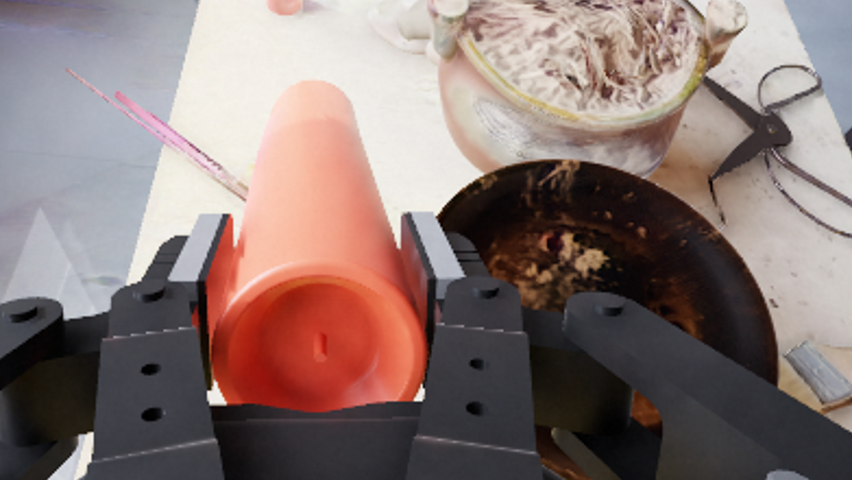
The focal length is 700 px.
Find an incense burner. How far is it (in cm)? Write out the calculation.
Pixel: (563, 94)
Edge pixels: (438, 58), (714, 66)
Size in the image = √((714 − 438)² + (66 − 58)²) = 276 px
True size ≈ 18.3 cm
Distance = focal length × true size ÷ size in the image = 700 × 18.3 ÷ 276 = 46.4 cm
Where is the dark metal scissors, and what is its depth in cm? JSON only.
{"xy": [765, 140], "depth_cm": 61.4}
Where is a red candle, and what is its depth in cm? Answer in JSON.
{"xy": [314, 228], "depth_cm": 13.2}
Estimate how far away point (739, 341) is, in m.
0.372
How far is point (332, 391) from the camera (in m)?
0.132
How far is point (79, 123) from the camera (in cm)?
123.0
